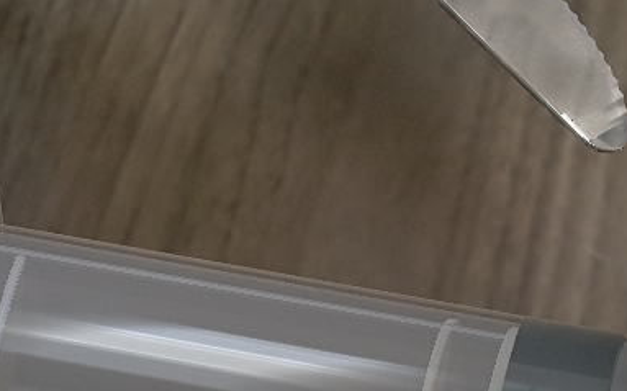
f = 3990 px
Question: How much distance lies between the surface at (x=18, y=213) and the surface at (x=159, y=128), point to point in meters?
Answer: 0.029 m

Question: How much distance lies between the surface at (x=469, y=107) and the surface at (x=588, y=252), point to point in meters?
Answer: 0.037 m

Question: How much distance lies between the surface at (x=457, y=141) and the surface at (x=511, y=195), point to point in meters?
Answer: 0.015 m

